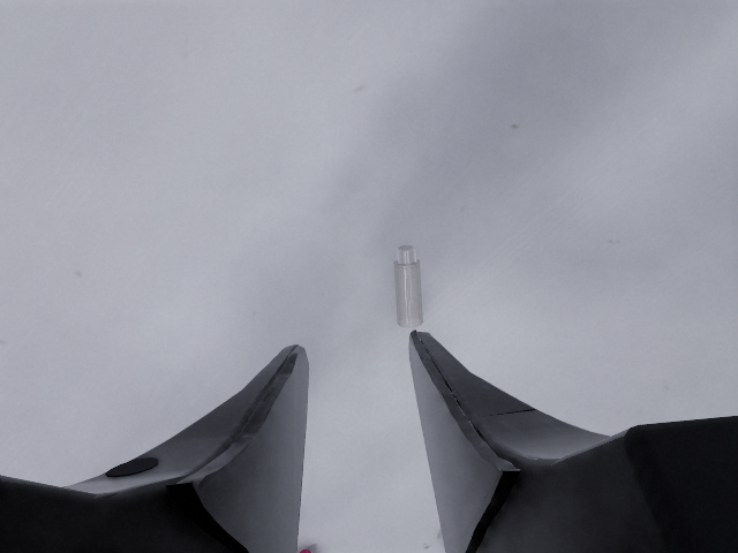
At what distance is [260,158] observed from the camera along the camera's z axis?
18.7 centimetres

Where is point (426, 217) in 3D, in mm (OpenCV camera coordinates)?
(21, -22, 191)

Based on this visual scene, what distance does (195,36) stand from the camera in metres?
0.175

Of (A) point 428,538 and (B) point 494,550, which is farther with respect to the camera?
(A) point 428,538

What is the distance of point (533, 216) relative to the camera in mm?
188

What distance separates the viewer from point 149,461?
0.245 feet

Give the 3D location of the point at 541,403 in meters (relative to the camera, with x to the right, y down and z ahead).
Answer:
(0.073, 0.054, 0.214)

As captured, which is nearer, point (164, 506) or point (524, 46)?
point (164, 506)

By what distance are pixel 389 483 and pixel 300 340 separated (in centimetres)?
8.1

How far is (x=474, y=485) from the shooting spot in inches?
3.00

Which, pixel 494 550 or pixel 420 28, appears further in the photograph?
pixel 420 28

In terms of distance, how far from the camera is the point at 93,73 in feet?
0.593

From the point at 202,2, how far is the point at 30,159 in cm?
8.9

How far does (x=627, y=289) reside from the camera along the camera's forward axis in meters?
0.195

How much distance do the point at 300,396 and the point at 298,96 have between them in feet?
0.347

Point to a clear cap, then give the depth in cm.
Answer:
(406, 287), 18.9 cm

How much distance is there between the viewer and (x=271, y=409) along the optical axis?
0.327 ft

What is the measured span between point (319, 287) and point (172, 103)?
3.40 inches
